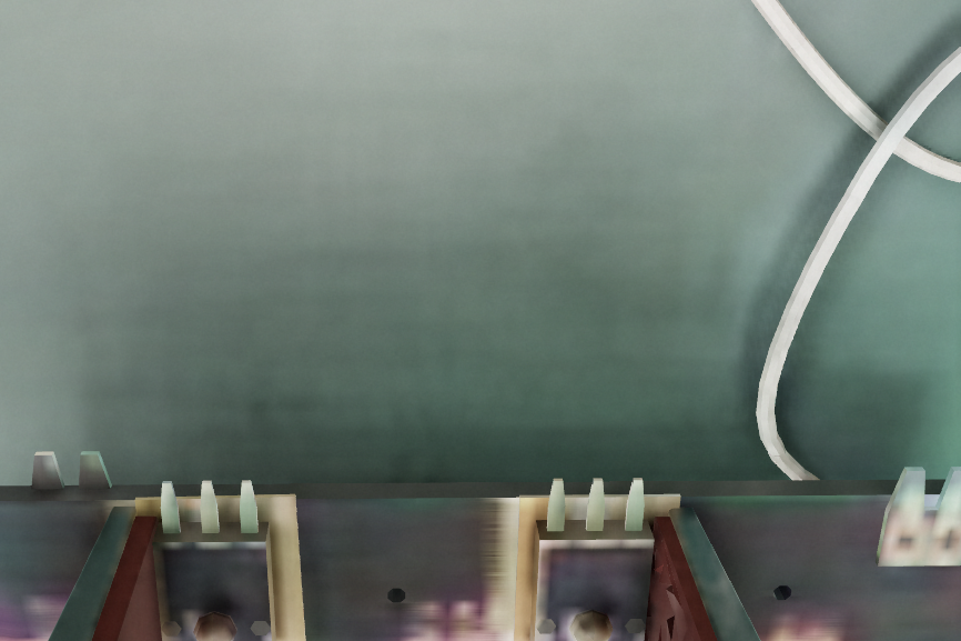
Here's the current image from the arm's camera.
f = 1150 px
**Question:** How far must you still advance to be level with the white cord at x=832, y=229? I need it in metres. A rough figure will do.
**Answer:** The white cord at x=832, y=229: 0.02 m.

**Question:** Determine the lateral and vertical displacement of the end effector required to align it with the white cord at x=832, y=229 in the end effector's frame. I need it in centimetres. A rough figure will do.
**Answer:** It's 6 cm to the right and 5 cm up in the gripper's frame.

